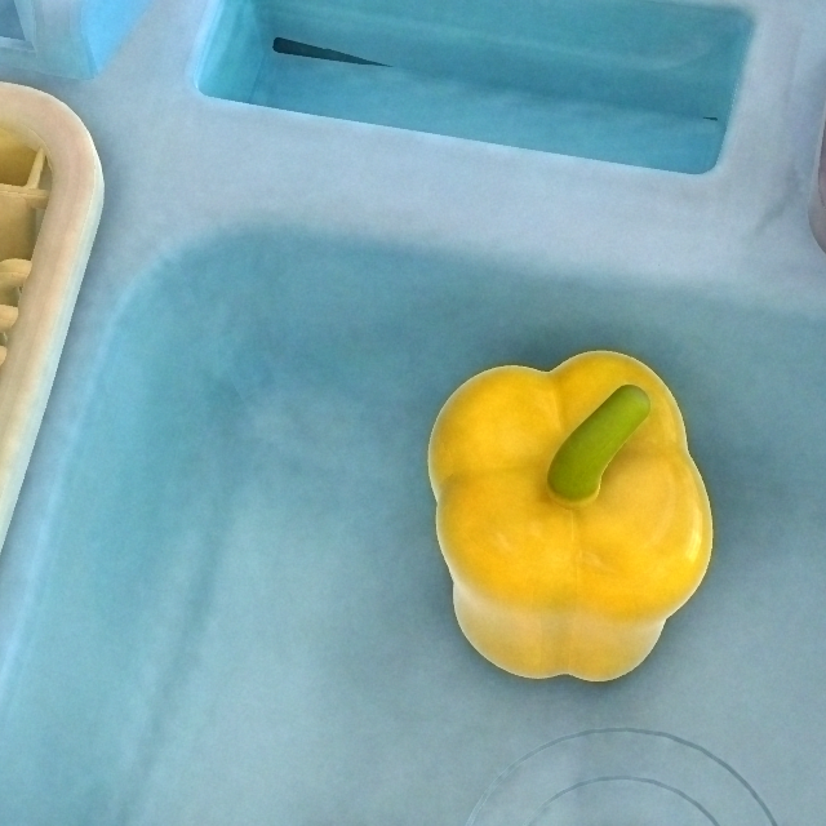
How wide should I open the fingers to get around the yellow bell pepper? 4.4 centimeters
Range to the yellow bell pepper? 36.5 centimeters
